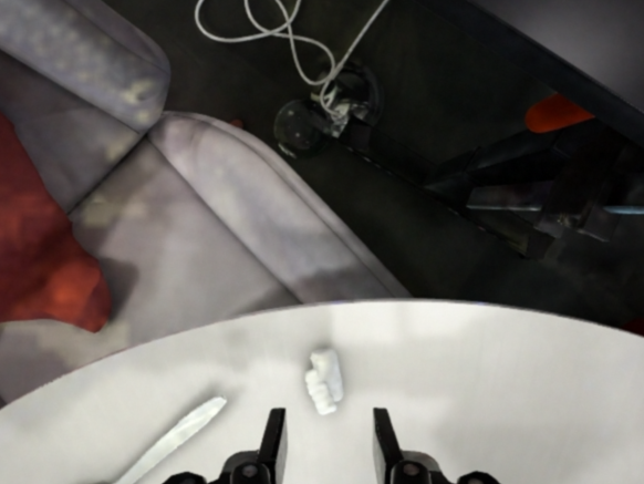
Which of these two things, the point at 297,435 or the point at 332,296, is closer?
the point at 297,435

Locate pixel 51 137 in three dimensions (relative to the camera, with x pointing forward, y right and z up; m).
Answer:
(0.399, -0.277, 0.106)

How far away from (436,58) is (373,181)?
0.323 m

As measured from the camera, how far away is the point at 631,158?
0.179 m

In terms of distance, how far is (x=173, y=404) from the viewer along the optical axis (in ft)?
0.742

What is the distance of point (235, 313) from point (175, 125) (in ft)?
0.790

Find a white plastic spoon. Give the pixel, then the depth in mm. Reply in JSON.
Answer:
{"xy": [187, 428], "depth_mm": 220}

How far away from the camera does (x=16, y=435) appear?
22.8cm

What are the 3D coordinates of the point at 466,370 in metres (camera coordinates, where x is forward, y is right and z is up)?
(0.225, 0.084, -0.074)

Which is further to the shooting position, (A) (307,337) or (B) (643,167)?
(B) (643,167)

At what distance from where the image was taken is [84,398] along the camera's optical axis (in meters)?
0.226

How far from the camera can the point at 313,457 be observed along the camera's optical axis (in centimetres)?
22.9

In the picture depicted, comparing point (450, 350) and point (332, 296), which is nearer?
point (450, 350)

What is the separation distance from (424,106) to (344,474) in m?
0.875

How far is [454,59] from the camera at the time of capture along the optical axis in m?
0.926

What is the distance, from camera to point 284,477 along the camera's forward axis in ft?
0.756

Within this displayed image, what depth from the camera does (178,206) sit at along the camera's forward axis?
1.633ft

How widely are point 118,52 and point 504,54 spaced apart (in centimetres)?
28.5
